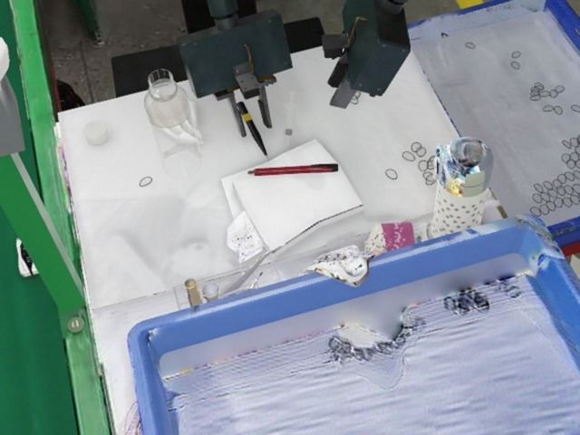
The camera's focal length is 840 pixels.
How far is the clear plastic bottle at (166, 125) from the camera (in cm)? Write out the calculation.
Real size ≈ 6.2 cm
Edge pixels: (150, 130), (192, 117)
Size in pixels = √((192 - 150)² + (130 - 117)²) = 44 px
Distance from the camera = focal length × real size / size in pixels = 840 × 6.2 / 44 = 118.4 cm
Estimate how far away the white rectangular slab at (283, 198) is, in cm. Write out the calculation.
Real size ≈ 15.4 cm
Edge pixels: (249, 217), (341, 168)
Size in pixels = √((341 - 249)² + (217 - 168)²) = 104 px
Distance from the camera = focal length × real size / size in pixels = 840 × 15.4 / 104 = 124.4 cm
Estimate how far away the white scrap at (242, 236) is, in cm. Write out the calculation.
Real size ≈ 4.5 cm
Edge pixels: (227, 245), (255, 230)
Size in pixels = √((255 - 227)² + (245 - 230)²) = 32 px
Distance from the camera = focal length × real size / size in pixels = 840 × 4.5 / 32 = 118.1 cm
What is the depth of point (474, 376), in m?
1.02
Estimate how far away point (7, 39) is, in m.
1.52
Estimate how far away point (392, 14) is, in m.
1.03
